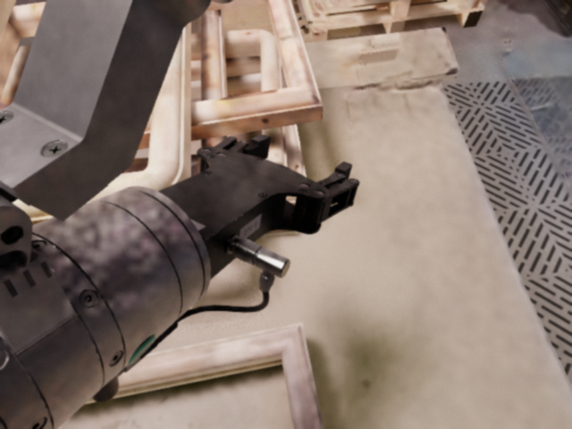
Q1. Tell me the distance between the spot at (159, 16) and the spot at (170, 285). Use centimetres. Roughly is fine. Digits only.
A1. 8

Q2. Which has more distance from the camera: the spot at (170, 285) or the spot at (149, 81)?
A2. spot at (170, 285)

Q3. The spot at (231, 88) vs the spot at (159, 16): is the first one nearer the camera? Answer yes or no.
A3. no

